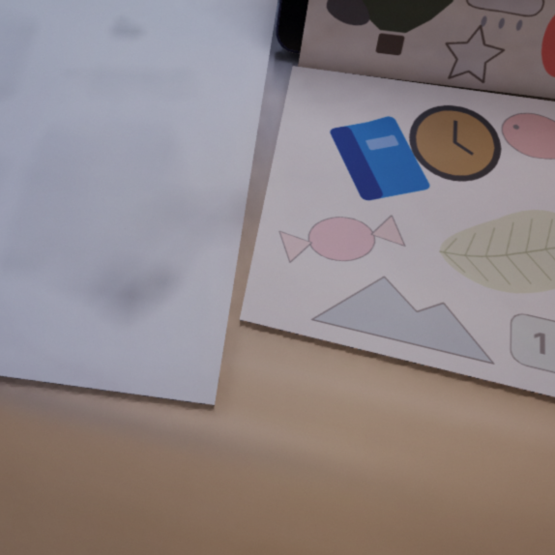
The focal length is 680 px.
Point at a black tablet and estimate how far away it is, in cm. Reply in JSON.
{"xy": [291, 24], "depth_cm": 34.0}
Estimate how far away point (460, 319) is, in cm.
28.0
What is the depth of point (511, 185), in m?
0.309
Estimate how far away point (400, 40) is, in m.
0.334
